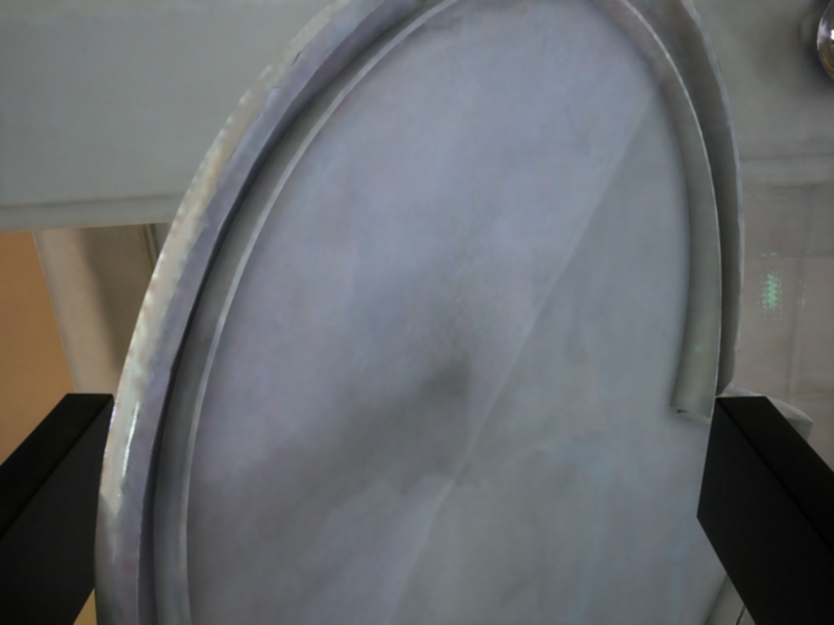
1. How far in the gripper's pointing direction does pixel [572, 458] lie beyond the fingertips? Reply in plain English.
Around 3.2 cm forward.
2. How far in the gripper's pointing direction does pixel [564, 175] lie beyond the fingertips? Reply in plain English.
Around 2.5 cm forward.
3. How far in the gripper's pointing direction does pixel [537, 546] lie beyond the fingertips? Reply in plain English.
Around 2.2 cm forward.
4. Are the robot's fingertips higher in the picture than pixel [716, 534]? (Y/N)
Y.
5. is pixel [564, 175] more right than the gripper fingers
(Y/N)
Y
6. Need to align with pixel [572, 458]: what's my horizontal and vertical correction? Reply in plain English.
Adjust 3.4 cm to the right and 2.8 cm down.
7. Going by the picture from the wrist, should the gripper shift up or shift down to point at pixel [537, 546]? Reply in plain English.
Down, in the camera frame.
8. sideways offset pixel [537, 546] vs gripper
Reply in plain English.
Around 2.6 cm to the right.
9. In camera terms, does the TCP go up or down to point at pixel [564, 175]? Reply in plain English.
Nudge it up.
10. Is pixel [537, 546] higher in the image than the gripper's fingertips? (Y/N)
N.
